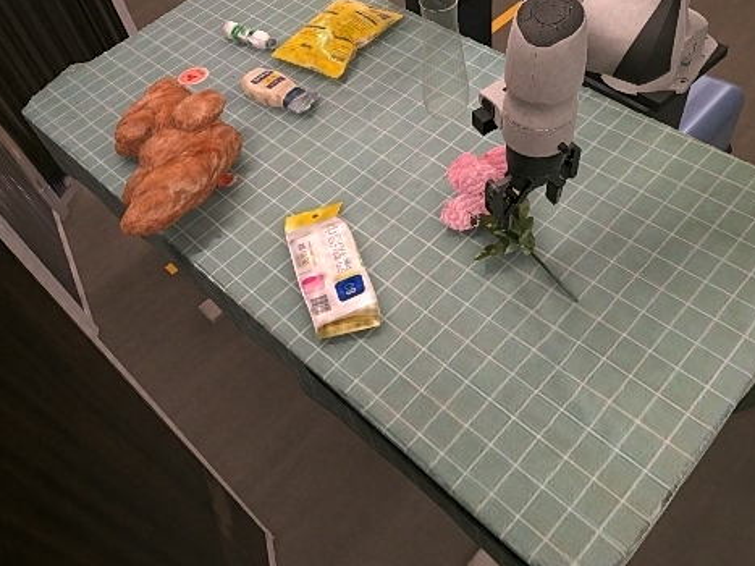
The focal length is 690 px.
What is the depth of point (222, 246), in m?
1.165
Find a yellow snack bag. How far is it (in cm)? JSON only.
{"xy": [348, 15], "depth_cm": 144.7}
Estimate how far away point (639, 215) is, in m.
1.079
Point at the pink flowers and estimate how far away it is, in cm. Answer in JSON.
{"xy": [468, 172], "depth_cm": 104.7}
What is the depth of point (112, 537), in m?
0.777
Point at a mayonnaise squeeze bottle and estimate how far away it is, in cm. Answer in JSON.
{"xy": [275, 84], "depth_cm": 134.4}
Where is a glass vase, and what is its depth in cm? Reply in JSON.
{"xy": [450, 83], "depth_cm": 120.1}
